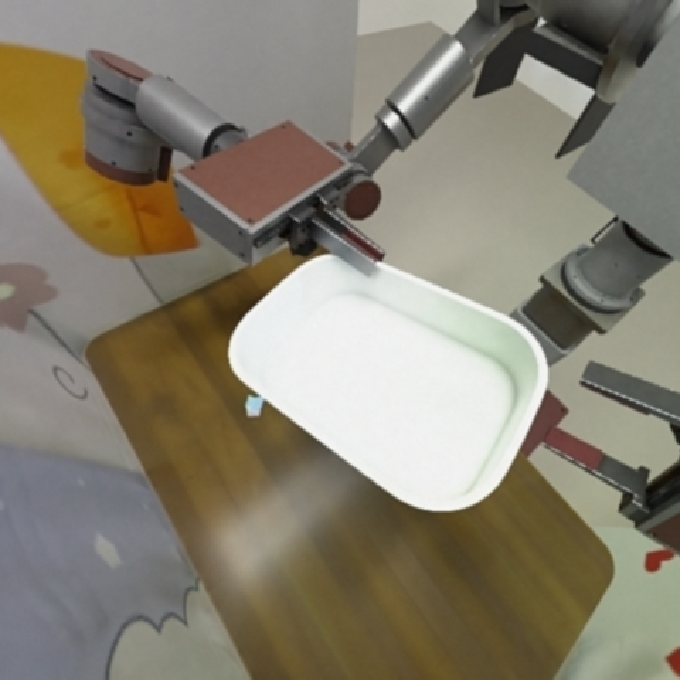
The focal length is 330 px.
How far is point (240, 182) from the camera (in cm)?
29.1
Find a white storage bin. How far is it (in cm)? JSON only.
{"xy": [451, 394], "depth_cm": 30.6}
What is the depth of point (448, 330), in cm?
32.7
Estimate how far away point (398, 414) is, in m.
0.300
